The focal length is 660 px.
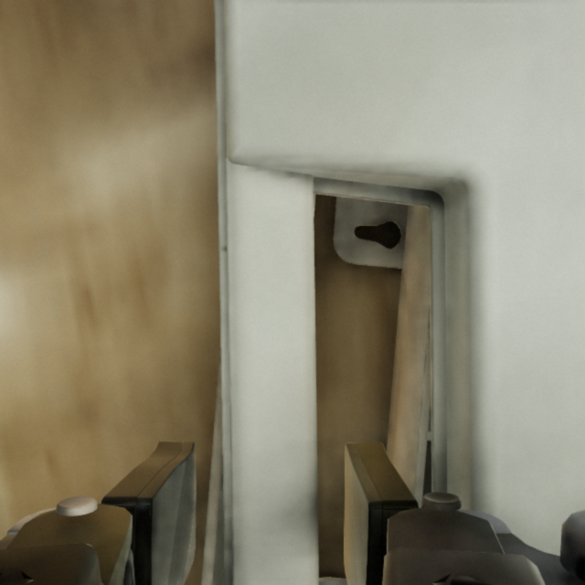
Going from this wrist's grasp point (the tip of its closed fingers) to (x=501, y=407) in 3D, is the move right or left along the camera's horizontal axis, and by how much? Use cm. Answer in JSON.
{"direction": "right", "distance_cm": 3.7}

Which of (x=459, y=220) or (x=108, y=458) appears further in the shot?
(x=108, y=458)

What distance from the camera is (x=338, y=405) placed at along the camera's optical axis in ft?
0.554

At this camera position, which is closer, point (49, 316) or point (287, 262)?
point (287, 262)

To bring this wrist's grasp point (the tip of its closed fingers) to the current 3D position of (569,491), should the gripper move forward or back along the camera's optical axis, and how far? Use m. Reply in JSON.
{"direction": "back", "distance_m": 0.019}

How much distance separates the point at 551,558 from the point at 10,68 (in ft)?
0.536

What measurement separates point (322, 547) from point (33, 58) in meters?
0.145

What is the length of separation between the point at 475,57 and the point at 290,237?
4.3 centimetres

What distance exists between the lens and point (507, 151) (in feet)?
0.339

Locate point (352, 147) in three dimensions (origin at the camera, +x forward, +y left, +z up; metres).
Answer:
(0.111, -0.010, 0.024)

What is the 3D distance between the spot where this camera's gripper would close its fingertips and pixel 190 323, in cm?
6.1

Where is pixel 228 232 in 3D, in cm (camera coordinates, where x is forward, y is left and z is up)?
(12.0, 1.2, 1.1)

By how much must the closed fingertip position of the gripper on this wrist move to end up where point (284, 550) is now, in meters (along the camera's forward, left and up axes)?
(0.001, -0.002, -0.010)

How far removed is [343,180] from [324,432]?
0.240 ft

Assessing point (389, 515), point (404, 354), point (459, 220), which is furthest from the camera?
point (404, 354)

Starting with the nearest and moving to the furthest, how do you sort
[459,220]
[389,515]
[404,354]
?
[389,515], [459,220], [404,354]

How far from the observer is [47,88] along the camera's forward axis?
0.554 ft

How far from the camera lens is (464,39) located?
0.105 meters

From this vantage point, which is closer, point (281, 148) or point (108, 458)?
point (281, 148)

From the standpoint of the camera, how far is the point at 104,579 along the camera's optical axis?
0.199 ft

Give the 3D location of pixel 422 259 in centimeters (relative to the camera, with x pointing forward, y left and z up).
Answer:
(13.8, -2.7, 0.7)

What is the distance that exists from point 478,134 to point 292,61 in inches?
1.34

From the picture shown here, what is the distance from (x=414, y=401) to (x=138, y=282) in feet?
0.253

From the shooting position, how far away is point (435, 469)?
0.407ft

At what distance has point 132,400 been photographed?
0.558 ft

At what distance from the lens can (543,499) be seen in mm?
103

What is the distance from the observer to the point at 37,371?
17.1 centimetres
